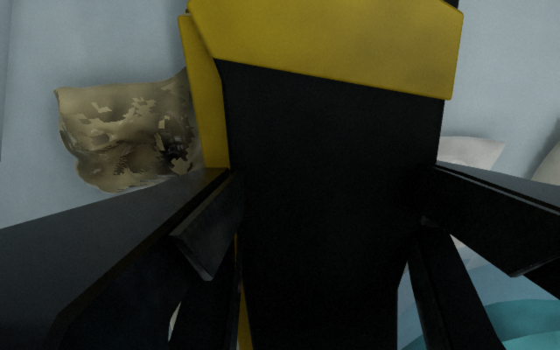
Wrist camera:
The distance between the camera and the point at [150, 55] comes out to 12.6 centimeters.
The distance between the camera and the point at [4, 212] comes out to 14.7 centimeters.
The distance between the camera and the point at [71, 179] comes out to 14.2 centimeters.
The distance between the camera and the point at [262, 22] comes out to 7.5 centimeters.
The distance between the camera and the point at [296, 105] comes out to 8.2 centimeters.
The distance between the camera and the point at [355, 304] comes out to 10.2 centimeters.
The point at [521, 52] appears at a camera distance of 12.5 centimeters.
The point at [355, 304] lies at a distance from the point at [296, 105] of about 4.5 centimeters.
